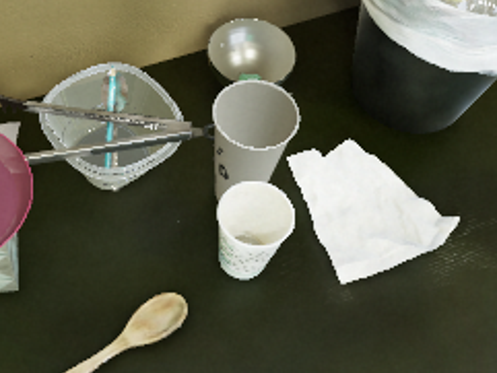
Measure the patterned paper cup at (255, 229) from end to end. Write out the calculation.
True size: about 12.0 cm
Endpoints: (255, 181), (255, 276)
Size in the image = 276 - 181 = 95 px
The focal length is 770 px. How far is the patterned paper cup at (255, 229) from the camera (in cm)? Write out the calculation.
Depth = focal length * true size / size in the image = 770 * 12.0 / 95 = 97.3 cm
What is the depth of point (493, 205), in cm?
104.7
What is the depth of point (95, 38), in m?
1.026
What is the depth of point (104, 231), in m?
0.984
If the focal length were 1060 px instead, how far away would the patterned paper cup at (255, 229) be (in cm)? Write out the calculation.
Depth = focal length * true size / size in the image = 1060 * 12.0 / 95 = 133.9 cm
